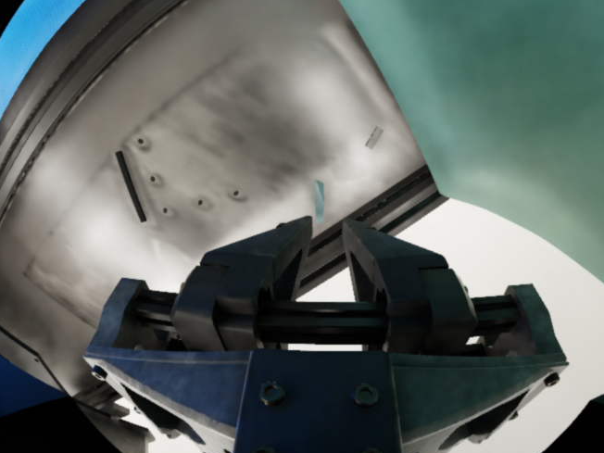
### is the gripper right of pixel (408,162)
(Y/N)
N

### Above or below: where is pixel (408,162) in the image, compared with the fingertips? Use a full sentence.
Pixel (408,162) appears above the fingertips in the image.

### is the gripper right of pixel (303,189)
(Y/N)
Y

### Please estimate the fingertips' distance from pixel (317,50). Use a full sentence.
The gap between the jaw tips and pixel (317,50) is about 9.1 centimetres.

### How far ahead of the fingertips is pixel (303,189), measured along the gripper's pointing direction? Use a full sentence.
In the gripper's forward direction, the gap from the tips to pixel (303,189) measures 1.5 centimetres.

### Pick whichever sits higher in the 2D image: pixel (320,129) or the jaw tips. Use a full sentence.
In the 2D image, pixel (320,129) appears higher than the jaw tips.

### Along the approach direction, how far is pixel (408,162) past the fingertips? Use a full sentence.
Along where the gripper points, the separation between its tips and pixel (408,162) is 3.5 centimetres.

